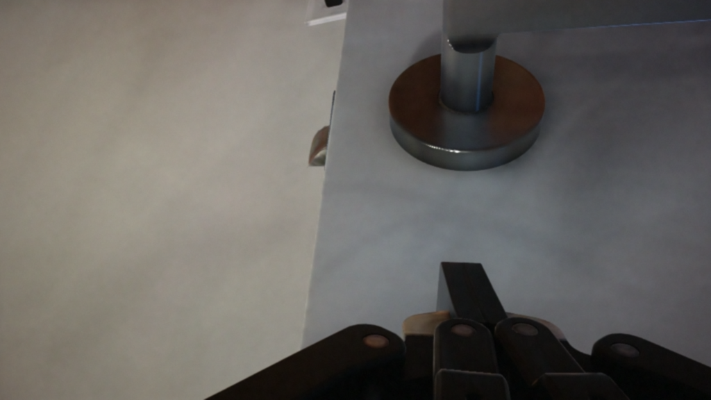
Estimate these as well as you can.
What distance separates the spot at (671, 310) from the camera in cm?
19.7 centimeters
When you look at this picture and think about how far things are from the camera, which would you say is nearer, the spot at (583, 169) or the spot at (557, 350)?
The spot at (557, 350)
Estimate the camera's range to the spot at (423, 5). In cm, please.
32.6 centimeters
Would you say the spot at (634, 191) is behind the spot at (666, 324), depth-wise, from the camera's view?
Yes
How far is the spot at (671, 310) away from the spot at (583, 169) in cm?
6.6 centimeters
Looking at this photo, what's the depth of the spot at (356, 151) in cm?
25.9 centimeters
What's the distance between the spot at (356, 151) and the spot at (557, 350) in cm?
15.6 centimeters
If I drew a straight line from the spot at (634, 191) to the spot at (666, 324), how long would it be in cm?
5.7 centimeters
